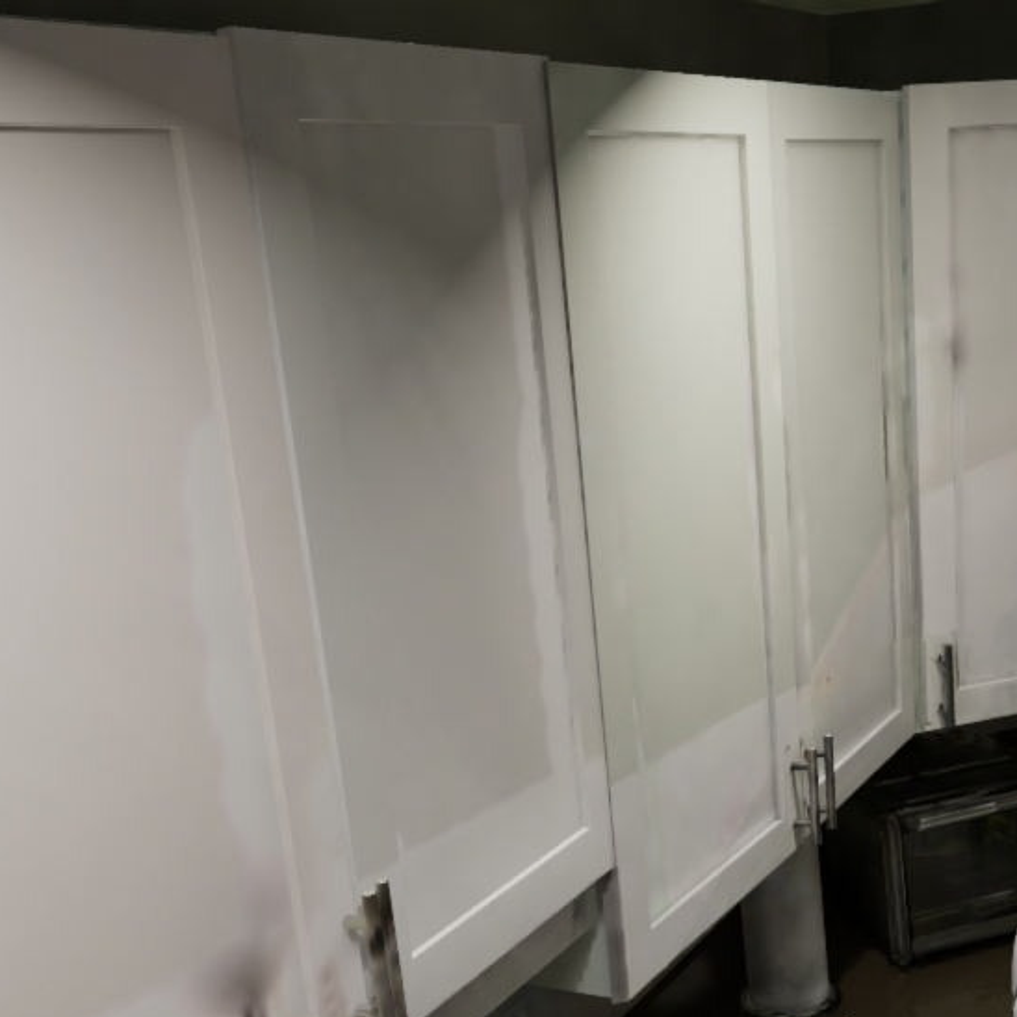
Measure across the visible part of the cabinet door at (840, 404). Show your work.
Real span: about 90.6 cm
Opposite edges: (831, 90), (852, 794)
Span in pixels = sqrt((852 - 831)^2 + (794 - 90)^2) = 704 px
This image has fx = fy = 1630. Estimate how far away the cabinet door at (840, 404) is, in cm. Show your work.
Depth = focal length * real span / span in pixels = 1630 * 90.6 / 704 = 209.8 cm
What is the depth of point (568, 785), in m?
1.570
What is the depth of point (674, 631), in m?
1.743
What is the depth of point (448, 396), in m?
1.346
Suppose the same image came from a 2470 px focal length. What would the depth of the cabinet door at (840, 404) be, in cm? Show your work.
Depth = focal length * real span / span in pixels = 2470 * 90.6 / 704 = 317.9 cm
